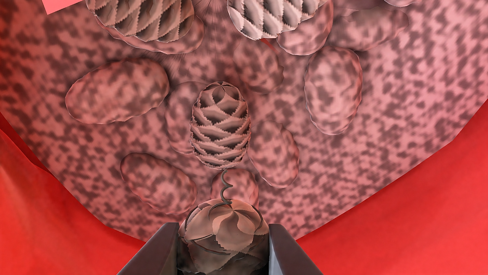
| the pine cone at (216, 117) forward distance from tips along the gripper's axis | 0.077m. |
